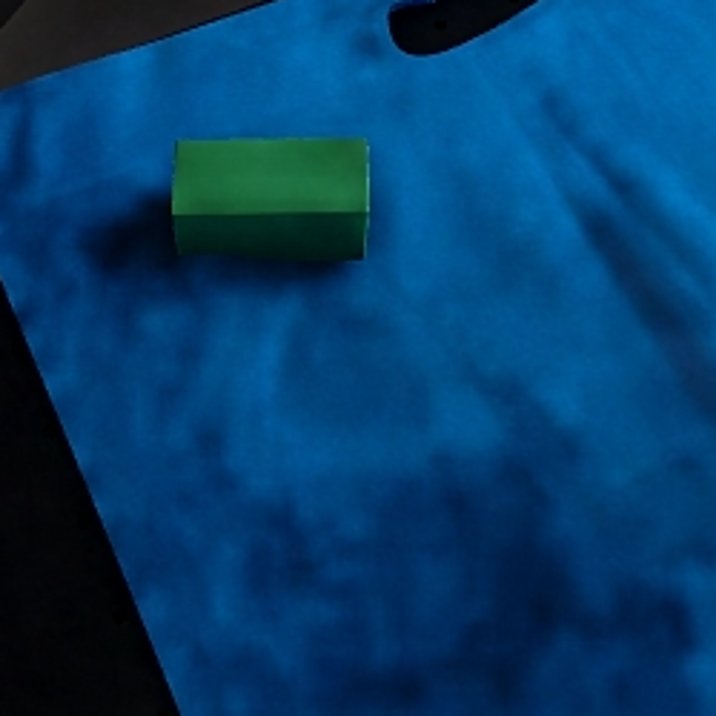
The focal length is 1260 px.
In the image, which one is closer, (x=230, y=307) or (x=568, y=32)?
(x=230, y=307)

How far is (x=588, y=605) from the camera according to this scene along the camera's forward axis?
1.163ft

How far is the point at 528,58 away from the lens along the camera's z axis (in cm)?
43.9

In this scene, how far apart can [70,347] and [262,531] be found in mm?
83

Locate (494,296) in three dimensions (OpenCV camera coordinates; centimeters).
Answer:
(4.2, -1.9, 39.7)

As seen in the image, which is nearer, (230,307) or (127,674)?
(127,674)

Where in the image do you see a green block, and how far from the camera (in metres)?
[244, 216], 0.374 metres

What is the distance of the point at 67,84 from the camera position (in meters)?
0.426

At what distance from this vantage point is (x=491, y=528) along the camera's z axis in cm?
36.4

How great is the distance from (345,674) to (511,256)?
5.51 inches

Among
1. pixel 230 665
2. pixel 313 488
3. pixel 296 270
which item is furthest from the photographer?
pixel 296 270

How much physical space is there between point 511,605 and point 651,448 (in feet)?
0.209

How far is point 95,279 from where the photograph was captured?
38.8 cm

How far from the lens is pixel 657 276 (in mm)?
403

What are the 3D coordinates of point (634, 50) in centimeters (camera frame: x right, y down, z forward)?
(9.7, -10.8, 44.2)

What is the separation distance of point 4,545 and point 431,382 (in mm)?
132

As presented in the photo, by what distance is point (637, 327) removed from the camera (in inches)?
15.54

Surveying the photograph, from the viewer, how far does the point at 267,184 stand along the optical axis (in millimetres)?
378
